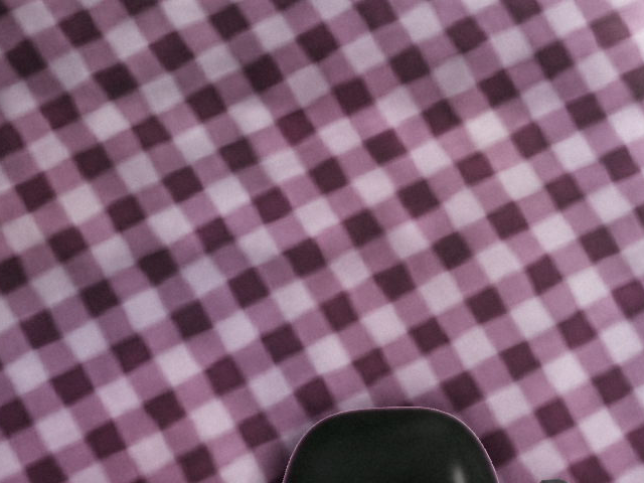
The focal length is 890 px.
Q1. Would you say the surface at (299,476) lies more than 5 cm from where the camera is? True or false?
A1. true

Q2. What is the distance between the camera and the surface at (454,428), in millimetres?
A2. approx. 109 mm

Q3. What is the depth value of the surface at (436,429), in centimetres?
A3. approx. 10.8 cm

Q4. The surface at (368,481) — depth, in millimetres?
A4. approx. 106 mm

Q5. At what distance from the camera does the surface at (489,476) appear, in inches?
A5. approx. 4.2 in

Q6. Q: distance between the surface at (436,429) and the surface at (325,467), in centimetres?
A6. approx. 1.4 cm

